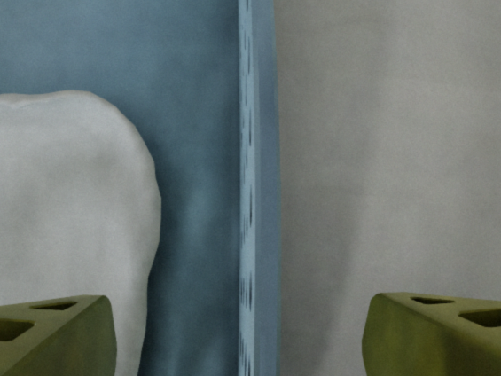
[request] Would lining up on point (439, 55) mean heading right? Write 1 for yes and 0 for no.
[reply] 1
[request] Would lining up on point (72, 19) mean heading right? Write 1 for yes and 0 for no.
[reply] 0
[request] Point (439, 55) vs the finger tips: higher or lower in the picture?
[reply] In the picture, point (439, 55) appears higher than the finger tips.
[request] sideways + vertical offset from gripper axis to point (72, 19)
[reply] Move 6.1 cm left and 5.8 cm up.
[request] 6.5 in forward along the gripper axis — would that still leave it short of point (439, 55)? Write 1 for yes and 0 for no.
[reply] 0
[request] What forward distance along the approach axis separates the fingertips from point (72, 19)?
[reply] About 11.8 cm, forward only.
